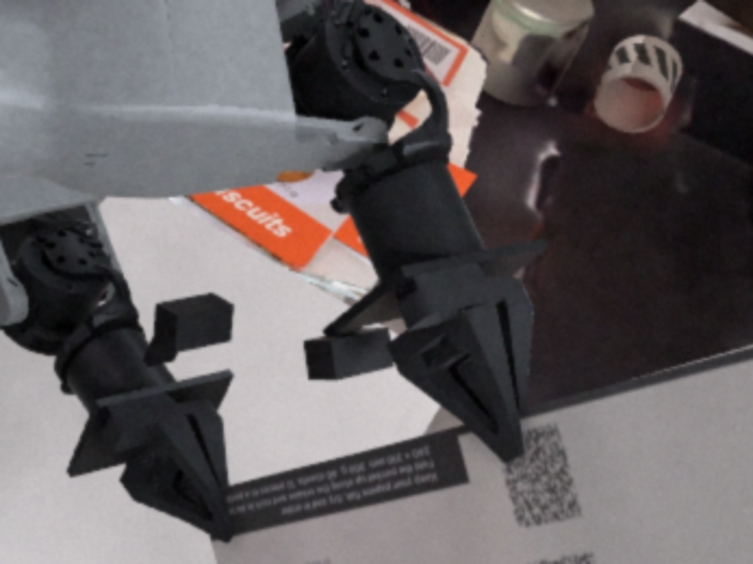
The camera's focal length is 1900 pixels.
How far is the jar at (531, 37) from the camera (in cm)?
219.1
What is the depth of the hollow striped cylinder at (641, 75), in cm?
222.6
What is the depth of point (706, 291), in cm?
216.4
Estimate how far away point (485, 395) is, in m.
0.99
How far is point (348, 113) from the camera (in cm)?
98.3
